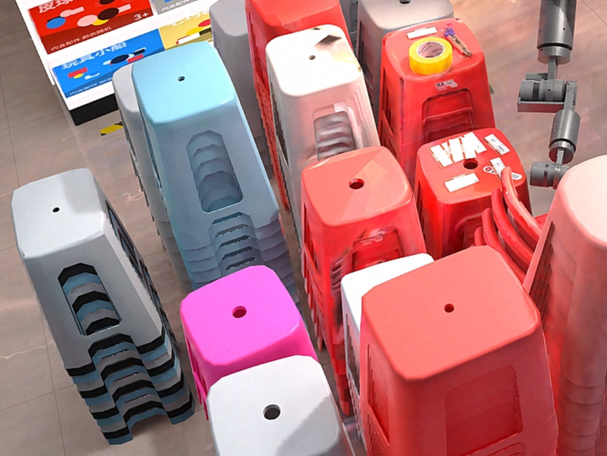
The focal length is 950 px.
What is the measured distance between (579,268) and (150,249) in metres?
2.33

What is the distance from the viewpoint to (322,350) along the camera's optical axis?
3411mm

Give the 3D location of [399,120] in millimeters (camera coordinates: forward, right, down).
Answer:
(2987, 304, -338)

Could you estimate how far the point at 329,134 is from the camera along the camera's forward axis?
112.61 inches

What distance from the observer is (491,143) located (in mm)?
2850

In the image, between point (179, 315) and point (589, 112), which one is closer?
point (179, 315)

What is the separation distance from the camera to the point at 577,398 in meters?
2.06

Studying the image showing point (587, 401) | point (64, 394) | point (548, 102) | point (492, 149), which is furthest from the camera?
point (64, 394)

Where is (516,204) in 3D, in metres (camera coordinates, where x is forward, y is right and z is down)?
(2.385, 0.540, -0.059)

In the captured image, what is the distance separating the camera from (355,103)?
279.5 cm

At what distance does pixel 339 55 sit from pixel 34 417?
1.68 meters

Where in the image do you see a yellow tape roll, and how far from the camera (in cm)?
(425, 68), 284.0 cm

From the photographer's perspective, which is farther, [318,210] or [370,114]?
[370,114]

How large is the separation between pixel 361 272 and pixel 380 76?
0.92 metres

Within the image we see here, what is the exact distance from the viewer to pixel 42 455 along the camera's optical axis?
3286mm

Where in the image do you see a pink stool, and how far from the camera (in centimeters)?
(588, 197), 186.9 centimeters

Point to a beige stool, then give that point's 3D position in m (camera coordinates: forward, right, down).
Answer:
(330,49), at (2.854, 0.083, -0.535)

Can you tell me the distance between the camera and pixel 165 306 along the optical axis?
144.17 inches

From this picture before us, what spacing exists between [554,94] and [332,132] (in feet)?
2.21

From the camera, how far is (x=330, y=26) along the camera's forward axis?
115.67 inches
